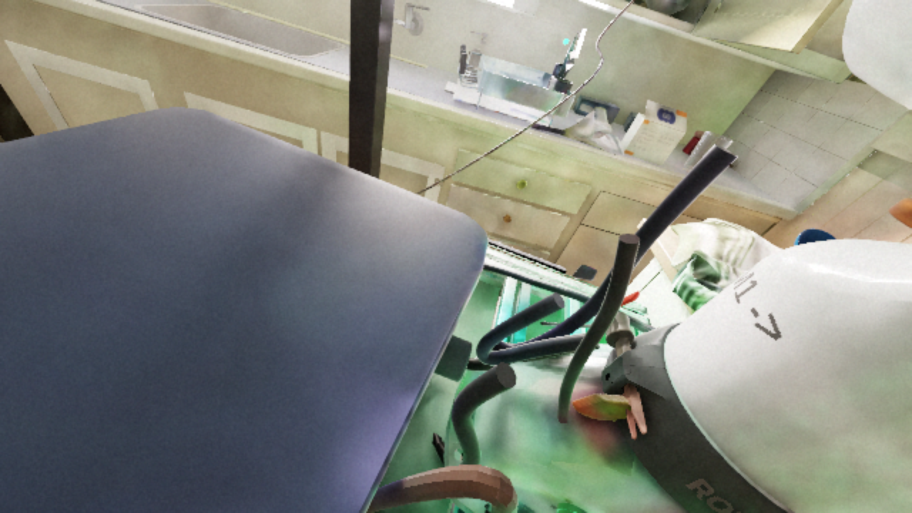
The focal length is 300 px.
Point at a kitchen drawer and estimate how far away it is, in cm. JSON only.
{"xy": [552, 224], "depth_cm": 113.2}
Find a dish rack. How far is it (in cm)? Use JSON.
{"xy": [492, 79], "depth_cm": 90.8}
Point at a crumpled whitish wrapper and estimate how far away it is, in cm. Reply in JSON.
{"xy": [583, 134], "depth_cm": 98.7}
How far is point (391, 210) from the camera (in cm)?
26.7
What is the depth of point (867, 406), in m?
0.105
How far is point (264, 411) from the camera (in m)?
0.134
